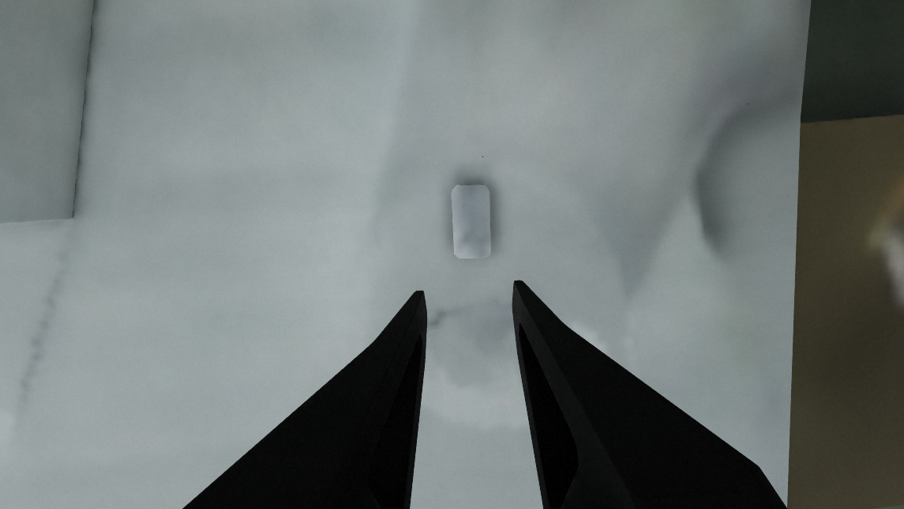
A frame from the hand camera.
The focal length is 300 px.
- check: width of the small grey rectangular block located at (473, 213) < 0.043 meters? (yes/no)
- yes
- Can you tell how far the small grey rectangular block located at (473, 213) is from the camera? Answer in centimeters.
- Maybe 15.2 centimeters.
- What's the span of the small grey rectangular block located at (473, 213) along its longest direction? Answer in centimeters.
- 3.8 centimeters or so.
